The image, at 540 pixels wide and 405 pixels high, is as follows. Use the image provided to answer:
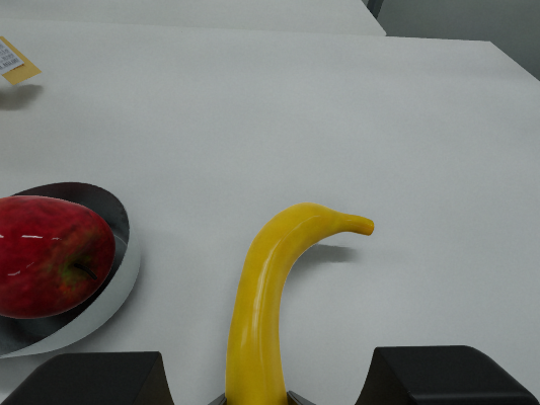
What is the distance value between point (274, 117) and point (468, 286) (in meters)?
0.270

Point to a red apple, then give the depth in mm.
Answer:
[23,263], 124 mm

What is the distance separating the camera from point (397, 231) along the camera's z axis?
0.241 meters

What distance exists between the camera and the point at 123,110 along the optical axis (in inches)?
12.55

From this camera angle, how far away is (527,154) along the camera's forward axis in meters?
0.323

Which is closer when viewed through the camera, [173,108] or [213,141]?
[213,141]

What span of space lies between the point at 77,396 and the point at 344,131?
339 mm

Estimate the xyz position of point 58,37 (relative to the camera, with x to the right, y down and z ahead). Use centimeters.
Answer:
(-38.1, -29.6, 42.7)

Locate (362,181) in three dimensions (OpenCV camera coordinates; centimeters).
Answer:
(10.0, -2.3, 27.6)

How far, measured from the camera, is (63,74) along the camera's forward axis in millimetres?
360

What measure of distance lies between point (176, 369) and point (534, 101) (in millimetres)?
588

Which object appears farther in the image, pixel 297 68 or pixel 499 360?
pixel 297 68

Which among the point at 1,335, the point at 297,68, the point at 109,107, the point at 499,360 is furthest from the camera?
the point at 297,68

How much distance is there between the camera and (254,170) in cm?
27.4

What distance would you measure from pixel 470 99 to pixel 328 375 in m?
0.440

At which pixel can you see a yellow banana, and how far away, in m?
(272, 256), 0.148 m

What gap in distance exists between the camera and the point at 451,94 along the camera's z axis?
39.6cm

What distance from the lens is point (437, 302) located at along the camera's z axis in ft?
0.672

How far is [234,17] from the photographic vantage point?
21.19 inches
